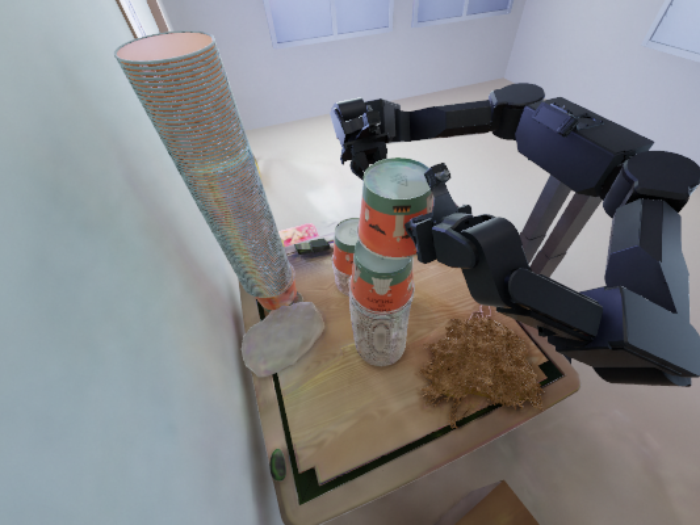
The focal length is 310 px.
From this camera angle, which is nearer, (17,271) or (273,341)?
(17,271)

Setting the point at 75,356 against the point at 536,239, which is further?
the point at 536,239

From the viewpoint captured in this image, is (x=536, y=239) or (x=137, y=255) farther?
(x=536, y=239)

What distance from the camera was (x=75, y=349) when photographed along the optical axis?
14.52 inches

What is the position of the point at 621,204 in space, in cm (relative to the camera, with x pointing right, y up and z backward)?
(54.9, 11.7, -59.8)

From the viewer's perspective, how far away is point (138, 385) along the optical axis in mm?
465

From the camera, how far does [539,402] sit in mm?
848

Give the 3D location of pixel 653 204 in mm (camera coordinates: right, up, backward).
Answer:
(550, 105, -534)

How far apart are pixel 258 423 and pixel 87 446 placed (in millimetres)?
776

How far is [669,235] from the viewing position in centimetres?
50.2

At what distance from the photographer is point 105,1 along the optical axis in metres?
0.881

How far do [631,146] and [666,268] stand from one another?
0.297 m

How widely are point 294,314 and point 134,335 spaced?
1.819 ft

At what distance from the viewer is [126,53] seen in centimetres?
53.2

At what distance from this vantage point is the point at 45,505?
0.913 ft

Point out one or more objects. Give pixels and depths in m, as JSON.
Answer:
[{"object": "flat grey slab", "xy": [262, 349], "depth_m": 0.961}, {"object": "orange paper cup", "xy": [384, 288], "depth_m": 0.660}]

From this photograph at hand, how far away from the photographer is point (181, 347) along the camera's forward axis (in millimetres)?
651

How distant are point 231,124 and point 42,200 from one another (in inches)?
13.18
